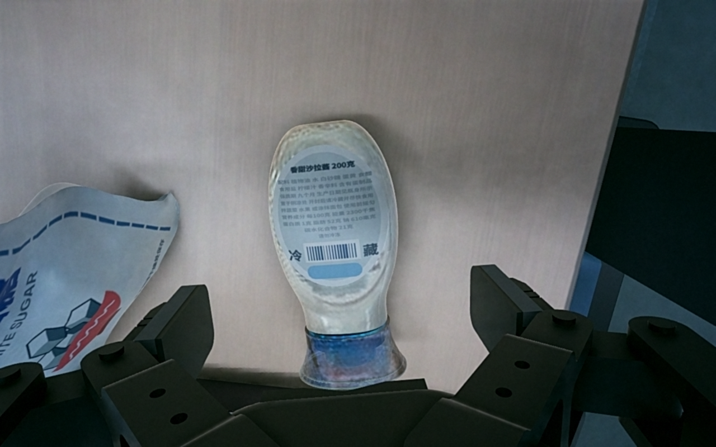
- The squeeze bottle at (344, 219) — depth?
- The squeeze bottle at (344, 219) sits about 226mm away.
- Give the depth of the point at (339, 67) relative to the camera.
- I'd say 249mm.
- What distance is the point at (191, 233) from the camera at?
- Approximately 271mm.
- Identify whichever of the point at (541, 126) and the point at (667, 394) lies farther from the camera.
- The more distant is the point at (541, 126).
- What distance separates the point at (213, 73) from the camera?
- 248mm from the camera.
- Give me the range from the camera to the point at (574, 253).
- Maybe 282mm.
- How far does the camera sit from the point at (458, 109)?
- Roughly 257mm from the viewpoint.
